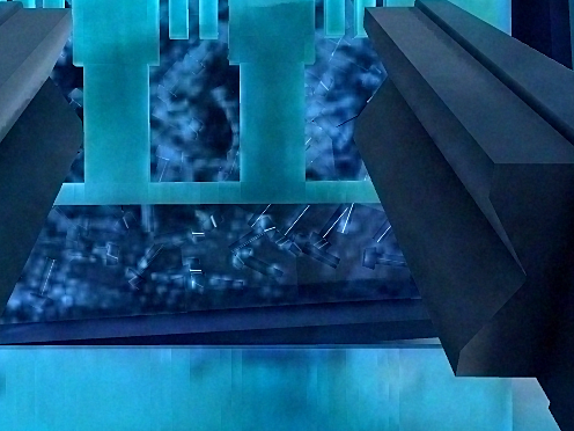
measured depth of the spot at (92, 324) ... 5 inches.
true distance the spot at (85, 327) to the spot at (528, 291) ... 4 inches.
the spot at (130, 2) distance from the spot at (108, 372) ... 3 inches.
the spot at (255, 373) observed depth ... 5 inches.
the spot at (92, 324)–the spot at (34, 39) distance ... 3 inches.
the spot at (34, 39) camera distance ... 3 inches.
closest to lens, the spot at (528, 291) or the spot at (130, 2) ... The spot at (528, 291).
the spot at (85, 327) distance to camera ... 5 inches.
